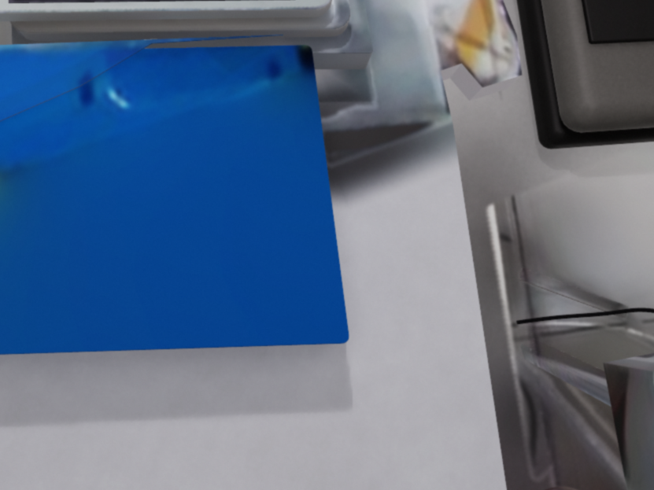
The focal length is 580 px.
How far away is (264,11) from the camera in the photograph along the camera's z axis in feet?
0.836

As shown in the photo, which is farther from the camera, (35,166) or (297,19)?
(297,19)

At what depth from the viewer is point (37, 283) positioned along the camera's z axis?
0.777ft

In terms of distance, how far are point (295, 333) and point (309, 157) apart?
0.076 m

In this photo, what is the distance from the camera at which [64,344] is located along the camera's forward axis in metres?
0.235

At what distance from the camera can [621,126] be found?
3.200 feet

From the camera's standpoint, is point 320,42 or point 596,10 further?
point 596,10

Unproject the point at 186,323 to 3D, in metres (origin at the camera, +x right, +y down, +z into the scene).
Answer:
(-0.058, 0.032, 0.241)

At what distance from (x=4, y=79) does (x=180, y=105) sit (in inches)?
2.87

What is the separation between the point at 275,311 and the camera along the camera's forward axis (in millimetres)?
245

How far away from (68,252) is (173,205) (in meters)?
0.046

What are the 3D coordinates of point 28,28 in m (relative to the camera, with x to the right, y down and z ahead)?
(-0.130, -0.094, 0.250)

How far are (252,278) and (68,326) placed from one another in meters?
0.075

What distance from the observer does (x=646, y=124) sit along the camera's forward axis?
981 mm

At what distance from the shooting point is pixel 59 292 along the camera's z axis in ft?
0.778

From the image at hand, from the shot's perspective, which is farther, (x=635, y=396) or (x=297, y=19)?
(x=635, y=396)

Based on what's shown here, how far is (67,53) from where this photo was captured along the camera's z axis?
24.7cm
